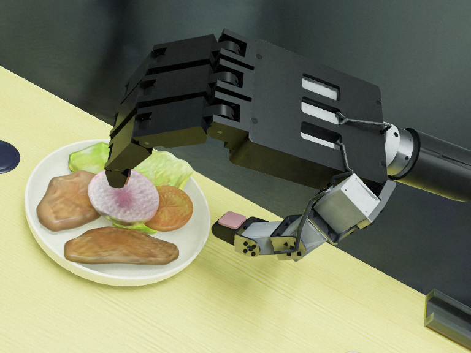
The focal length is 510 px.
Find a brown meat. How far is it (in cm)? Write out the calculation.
Location: (111, 240)
Opposite edges: (63, 245), (176, 246)
Size in pixels = √((176 - 63)² + (246 - 245)²) = 113 px
Actual size ≈ 12.7 cm
Depth = focal length × actual size / size in pixels = 510 × 12.7 / 113 = 57.3 cm
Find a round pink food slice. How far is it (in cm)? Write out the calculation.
Location: (134, 199)
Opposite edges: (89, 197), (158, 197)
Size in pixels = 158 - 89 = 69 px
Actual size ≈ 8.2 cm
Depth = focal length × actual size / size in pixels = 510 × 8.2 / 69 = 60.6 cm
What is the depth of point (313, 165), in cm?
40.5
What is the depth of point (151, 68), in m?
0.430
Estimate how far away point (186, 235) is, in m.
0.620
